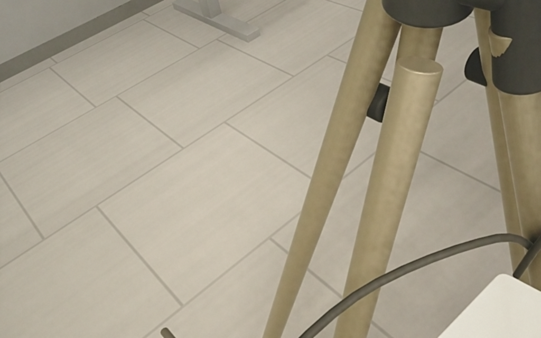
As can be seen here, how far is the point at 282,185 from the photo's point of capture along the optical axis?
1.43 metres

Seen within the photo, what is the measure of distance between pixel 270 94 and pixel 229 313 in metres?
0.86

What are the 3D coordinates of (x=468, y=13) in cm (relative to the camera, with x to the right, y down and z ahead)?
(11.1, -8.7, 27.8)

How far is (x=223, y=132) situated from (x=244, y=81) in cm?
29.9

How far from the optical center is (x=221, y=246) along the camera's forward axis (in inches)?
51.33

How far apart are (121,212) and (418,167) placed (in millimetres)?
869

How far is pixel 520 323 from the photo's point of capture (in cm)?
29.2

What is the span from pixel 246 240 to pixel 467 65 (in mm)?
1013

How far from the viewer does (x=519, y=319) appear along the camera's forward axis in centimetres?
29.4

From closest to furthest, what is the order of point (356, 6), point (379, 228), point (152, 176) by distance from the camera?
point (379, 228)
point (152, 176)
point (356, 6)

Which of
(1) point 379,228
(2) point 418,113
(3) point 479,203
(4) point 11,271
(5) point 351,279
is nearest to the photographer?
(2) point 418,113

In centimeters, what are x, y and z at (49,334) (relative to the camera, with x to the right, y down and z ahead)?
(-53.7, 40.2, 120.4)

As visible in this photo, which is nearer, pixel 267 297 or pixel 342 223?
pixel 267 297

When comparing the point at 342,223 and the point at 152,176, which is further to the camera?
the point at 152,176

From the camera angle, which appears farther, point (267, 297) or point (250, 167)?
point (250, 167)

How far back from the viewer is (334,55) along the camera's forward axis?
6.154 feet

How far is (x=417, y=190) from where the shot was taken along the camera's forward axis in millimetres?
1323

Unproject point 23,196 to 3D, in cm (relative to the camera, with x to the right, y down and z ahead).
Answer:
(-80.0, 8.8, 160.2)

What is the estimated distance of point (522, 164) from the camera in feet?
1.00

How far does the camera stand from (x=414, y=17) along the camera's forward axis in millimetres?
275

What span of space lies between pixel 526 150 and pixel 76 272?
1.27 metres

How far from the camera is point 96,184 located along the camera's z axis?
5.185ft

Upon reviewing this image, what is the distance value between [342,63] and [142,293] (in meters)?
1.09
